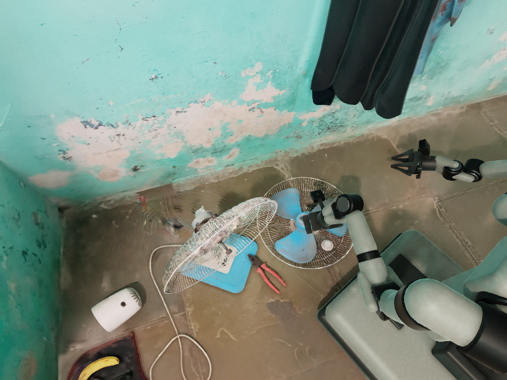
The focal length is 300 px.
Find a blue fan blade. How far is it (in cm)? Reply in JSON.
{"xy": [301, 249], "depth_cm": 121.6}
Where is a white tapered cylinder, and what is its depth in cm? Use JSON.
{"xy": [126, 301], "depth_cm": 106.1}
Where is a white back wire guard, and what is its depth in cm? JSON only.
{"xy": [203, 247], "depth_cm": 91.2}
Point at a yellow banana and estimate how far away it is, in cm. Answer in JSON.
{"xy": [98, 364], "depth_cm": 101.5}
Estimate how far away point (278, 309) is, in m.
1.13
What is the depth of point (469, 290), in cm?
58.3
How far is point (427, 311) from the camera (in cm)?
50.5
